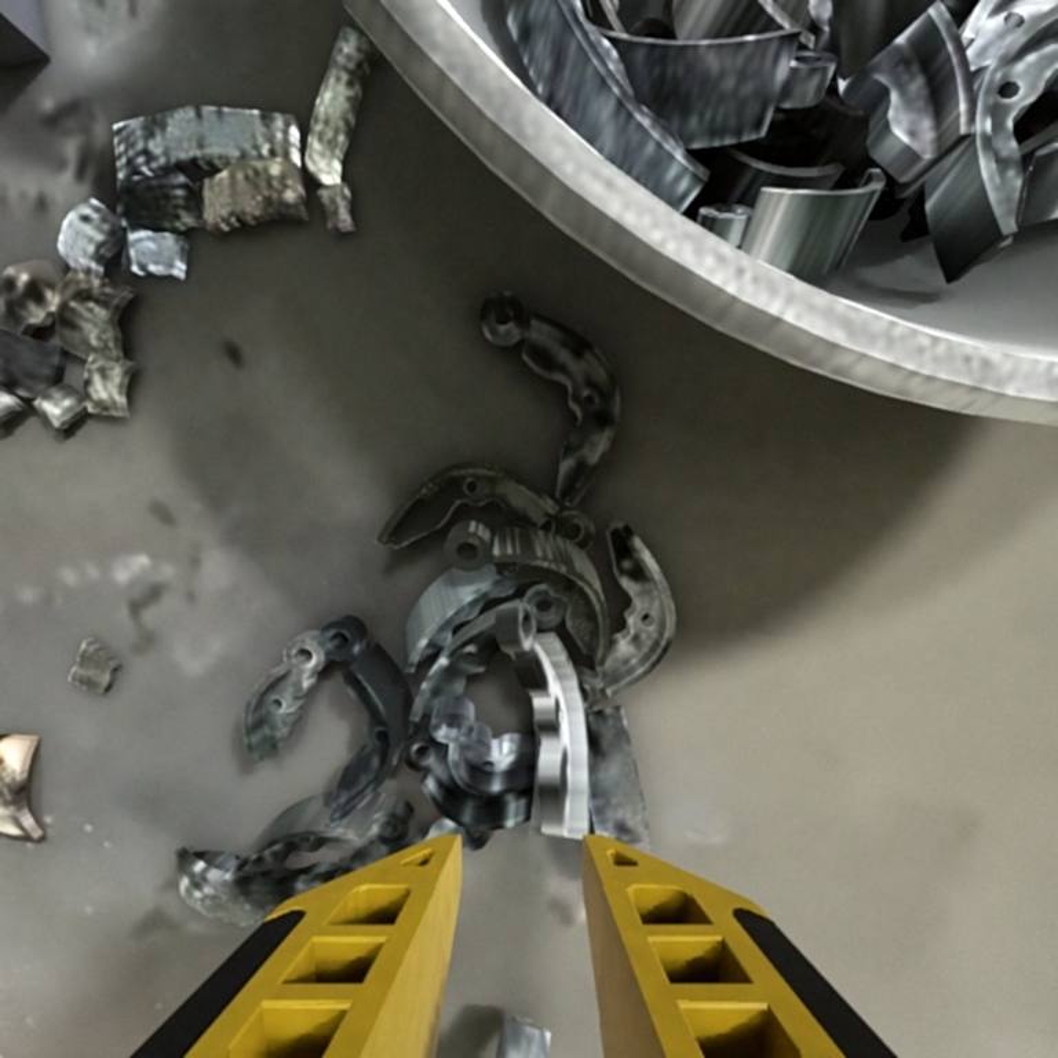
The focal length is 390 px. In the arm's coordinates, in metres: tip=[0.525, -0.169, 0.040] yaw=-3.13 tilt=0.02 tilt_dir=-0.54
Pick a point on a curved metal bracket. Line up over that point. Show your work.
Curved metal bracket: at (562, 718)
Where the gripper would land: (528, 683)
Offset right in the picture ≈ 0.014 m
Offset up in the picture ≈ -0.003 m
Picture right, in the arm's axes = (cos(yaw), sin(yaw)) = (cos(-3.13), sin(-3.13)) = (-1.000, -0.012)
Picture up, in the arm's axes = (-sin(yaw), cos(yaw)) = (0.012, -1.000)
Move = offset right × picture right + offset up × picture up = 0.014 × (-1.000, -0.012) + (-0.003) × (0.012, -1.000) = (-0.014, 0.003) m
Goal = tip + move = (0.525, -0.169) + (-0.014, 0.003) = (0.511, -0.166) m
Length of the move = √((-0.014)² + 0.003²) = 0.014 m
Lined up to begin with (within 0.02 m)? 0.014 < 0.02, so yes
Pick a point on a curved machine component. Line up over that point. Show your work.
Curved machine component: at (509, 770)
Where the gripper would land: (528, 683)
Offset right in the picture ≈ -0.007 m
Offset up in the picture ≈ -0.030 m
Picture right, in the arm's axes = (cos(yaw), sin(yaw)) = (cos(-3.13), sin(-3.13)) = (-1.000, -0.012)
Picture up, in the arm's axes = (-sin(yaw), cos(yaw)) = (0.012, -1.000)
Move = offset right × picture right + offset up × picture up = -0.007 × (-1.000, -0.012) + (-0.030) × (0.012, -1.000) = (0.007, 0.030) m
Goal = tip + move = (0.525, -0.169) + (0.007, 0.030) = (0.532, -0.139) m
Length of the move = √(0.007² + 0.030²) = 0.031 m
Lined up to begin with (within 0.02 m)? 0.031 ≥ 0.02, so no
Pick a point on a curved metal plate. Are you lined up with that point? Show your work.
Curved metal plate: at (762, 73)
Where the gripper would land: (528, 683)
Offset right in the picture ≈ 0.067 m
Offset up in the picture ≈ 0.203 m
Picture right, in the arm's axes = (cos(yaw), sin(yaw)) = (cos(-3.13), sin(-3.13)) = (-1.000, -0.012)
Picture up, in the arm's axes = (-sin(yaw), cos(yaw)) = (0.012, -1.000)
Move = offset right × picture right + offset up × picture up = 0.067 × (-1.000, -0.012) + 0.203 × (0.012, -1.000) = (-0.065, -0.204) m
Goal = tip + move = (0.525, -0.169) + (-0.065, -0.204) = (0.460, -0.373) m
Length of the move = √((-0.065)² + (-0.204)²) = 0.214 m
Lined up (within 0.02 m)? 0.214 ≥ 0.02, so no
